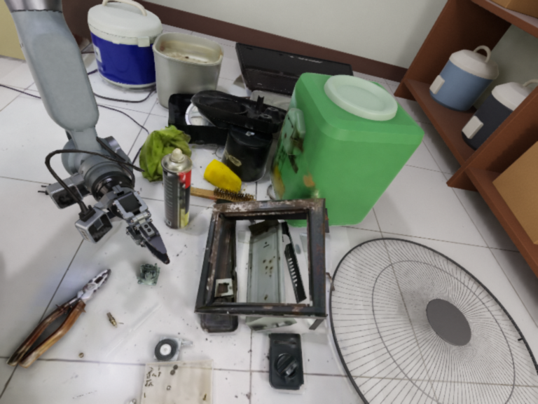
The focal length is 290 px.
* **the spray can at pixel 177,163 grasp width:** 6.1 cm.
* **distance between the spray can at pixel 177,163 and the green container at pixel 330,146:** 33.0 cm.
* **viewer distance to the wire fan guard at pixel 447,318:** 67.1 cm.
